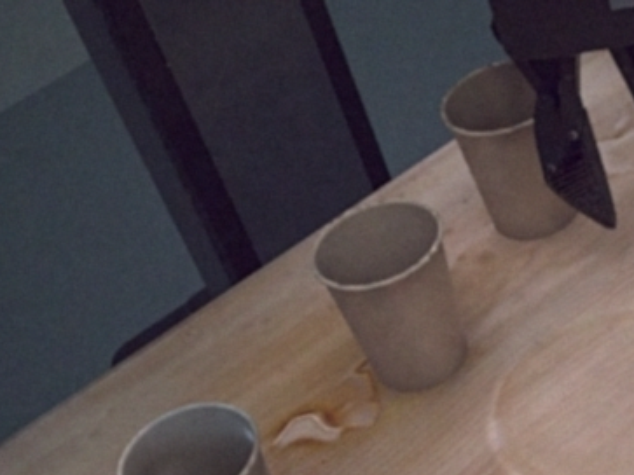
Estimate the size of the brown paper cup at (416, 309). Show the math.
True span ≈ 10.2 cm
Edges: (355, 209), (455, 373)
Apparent span = √((455 − 355)² + (373 − 209)²) = 192 px
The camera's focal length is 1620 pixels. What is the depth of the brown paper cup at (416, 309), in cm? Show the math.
Distance from the camera = focal length × true span / apparent span = 1620 × 10.2 / 192 = 86.1 cm
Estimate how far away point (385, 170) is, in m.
1.227
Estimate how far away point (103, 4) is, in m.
1.034
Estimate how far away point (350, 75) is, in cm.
117.0
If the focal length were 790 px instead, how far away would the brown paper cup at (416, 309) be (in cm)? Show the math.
Distance from the camera = focal length × true span / apparent span = 790 × 10.2 / 192 = 42.0 cm
